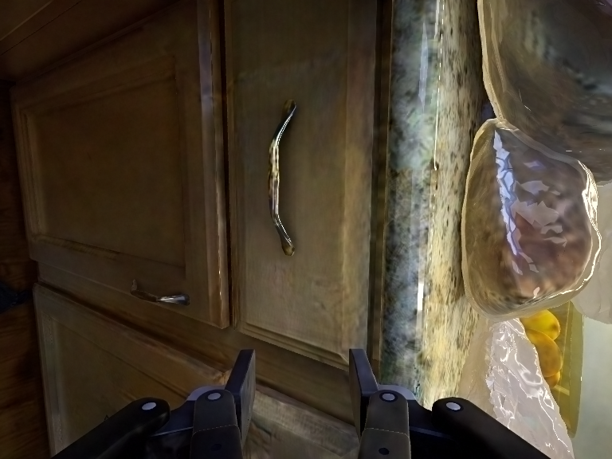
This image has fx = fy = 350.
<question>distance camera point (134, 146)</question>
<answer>43.3 centimeters</answer>
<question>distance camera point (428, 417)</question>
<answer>10.9 centimeters</answer>
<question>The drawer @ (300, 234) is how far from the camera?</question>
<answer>28.8 centimeters</answer>
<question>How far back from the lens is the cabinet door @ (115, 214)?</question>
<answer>48.1 centimeters</answer>
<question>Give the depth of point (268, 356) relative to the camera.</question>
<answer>35.5 centimeters</answer>
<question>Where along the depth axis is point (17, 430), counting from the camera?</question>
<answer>81.1 centimeters</answer>
